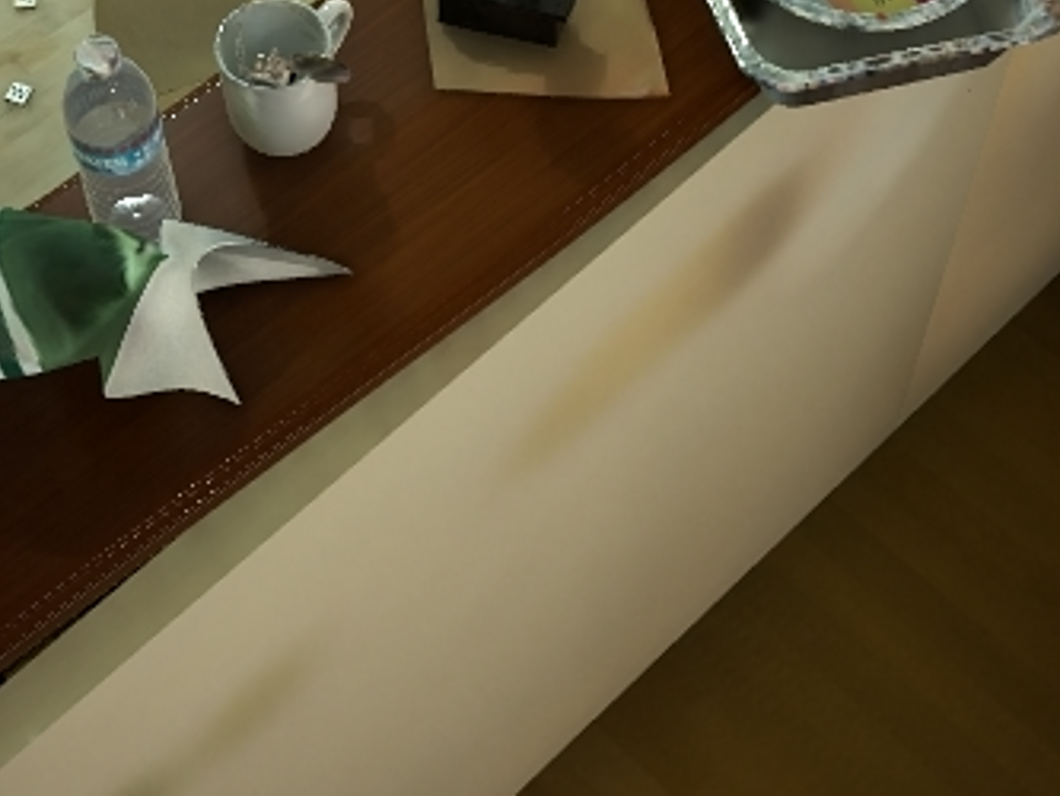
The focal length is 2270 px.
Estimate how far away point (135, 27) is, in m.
1.95
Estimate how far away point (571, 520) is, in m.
2.04
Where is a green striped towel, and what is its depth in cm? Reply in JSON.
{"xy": [14, 281], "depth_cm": 151.6}
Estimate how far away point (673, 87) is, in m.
1.70
